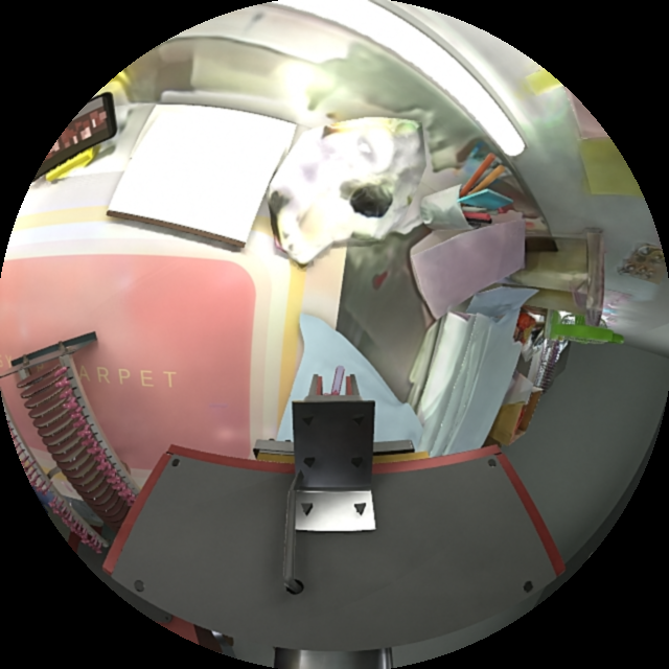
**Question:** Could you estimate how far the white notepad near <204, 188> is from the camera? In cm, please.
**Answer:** 19.0 centimetres.

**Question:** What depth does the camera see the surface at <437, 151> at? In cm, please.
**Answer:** 23.4 centimetres.

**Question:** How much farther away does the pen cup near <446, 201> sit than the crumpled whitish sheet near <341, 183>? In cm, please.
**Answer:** 5.5 centimetres.

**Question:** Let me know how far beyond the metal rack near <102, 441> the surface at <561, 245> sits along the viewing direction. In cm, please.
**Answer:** 15.0 centimetres.

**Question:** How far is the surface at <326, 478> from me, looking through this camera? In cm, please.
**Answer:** 7.2 centimetres.

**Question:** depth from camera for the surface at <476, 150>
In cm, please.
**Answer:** 20.1 centimetres.

